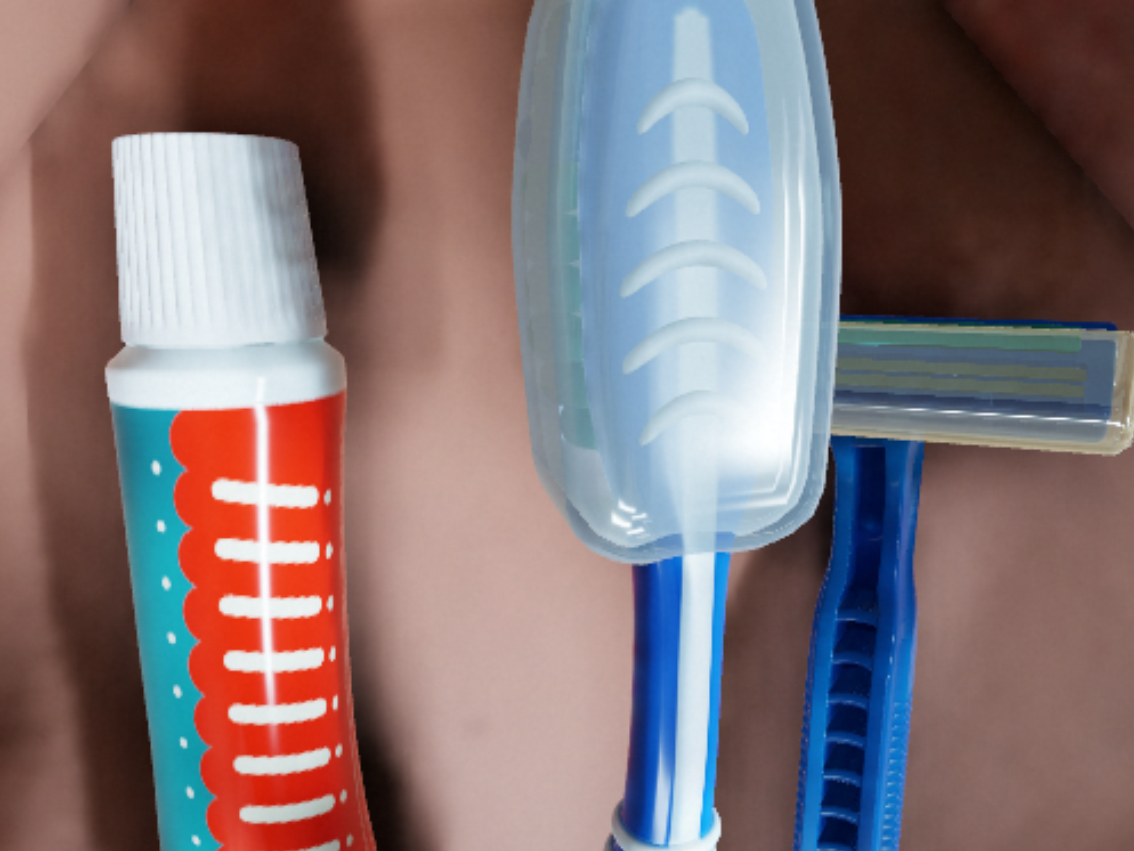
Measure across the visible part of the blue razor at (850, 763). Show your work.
Actual span ≈ 1.1 cm
Endpoints: (798, 760), (905, 768)
Apparent span = √((905 − 798)² + (768 − 760)²) = 107 px
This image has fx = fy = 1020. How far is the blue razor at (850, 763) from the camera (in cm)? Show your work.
Depth = focal length × actual span / apparent span = 1020 × 1.1 / 107 = 10.5 cm
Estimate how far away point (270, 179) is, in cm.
8.6
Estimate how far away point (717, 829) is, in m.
0.075
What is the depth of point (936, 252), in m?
0.102
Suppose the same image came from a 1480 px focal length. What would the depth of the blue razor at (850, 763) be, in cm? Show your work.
Depth = focal length × actual span / apparent span = 1480 × 1.1 / 107 = 15.2 cm
